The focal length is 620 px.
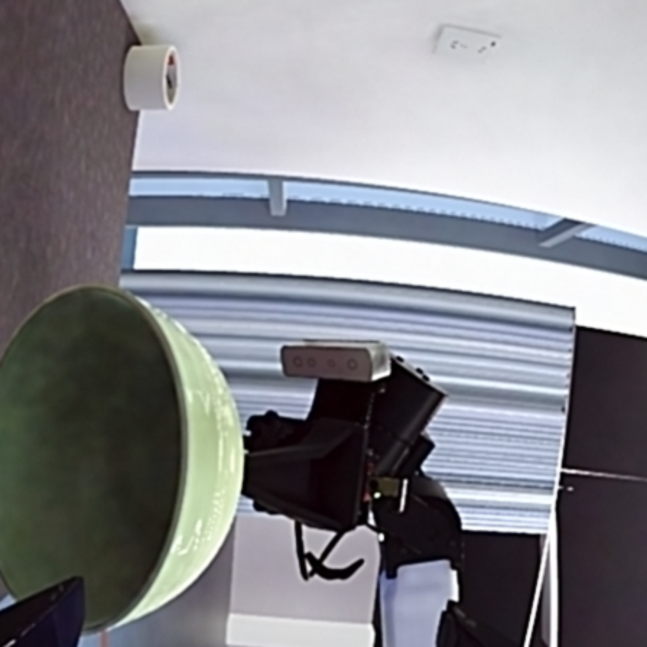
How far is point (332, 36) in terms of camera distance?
90.9cm

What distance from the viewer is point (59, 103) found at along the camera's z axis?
2.102 feet

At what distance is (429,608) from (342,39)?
817mm

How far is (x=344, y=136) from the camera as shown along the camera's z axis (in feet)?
4.334

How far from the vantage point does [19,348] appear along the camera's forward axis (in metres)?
0.275

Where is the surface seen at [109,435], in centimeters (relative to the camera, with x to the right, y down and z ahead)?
(-11.2, 5.6, 31.0)

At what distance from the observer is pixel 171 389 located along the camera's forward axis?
298 millimetres

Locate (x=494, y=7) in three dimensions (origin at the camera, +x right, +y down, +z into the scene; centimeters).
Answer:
(23.1, -44.3, 77.2)

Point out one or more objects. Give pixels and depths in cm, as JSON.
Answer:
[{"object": "green bowl", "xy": [114, 436], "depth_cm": 31.0}]

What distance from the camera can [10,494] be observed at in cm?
27.7

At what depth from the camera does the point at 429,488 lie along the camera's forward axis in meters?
0.444

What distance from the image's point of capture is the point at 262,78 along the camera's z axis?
1.069 metres
